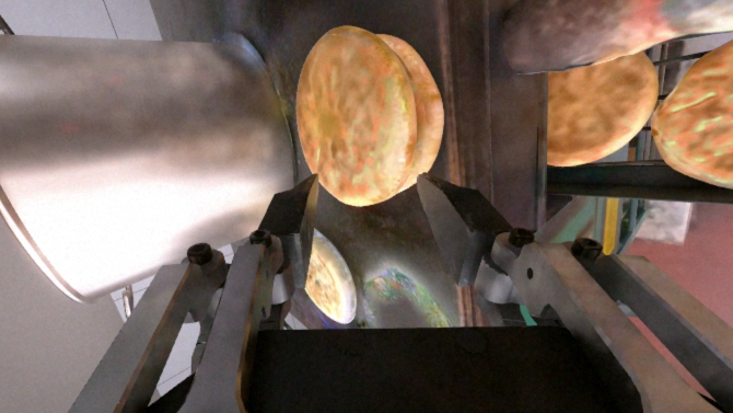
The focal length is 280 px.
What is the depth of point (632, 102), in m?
0.25
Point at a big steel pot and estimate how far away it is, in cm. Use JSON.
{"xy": [200, 122], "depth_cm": 28.5}
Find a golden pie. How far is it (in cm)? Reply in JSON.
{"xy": [368, 132], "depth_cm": 17.3}
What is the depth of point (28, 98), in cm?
21.9
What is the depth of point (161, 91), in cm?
27.1
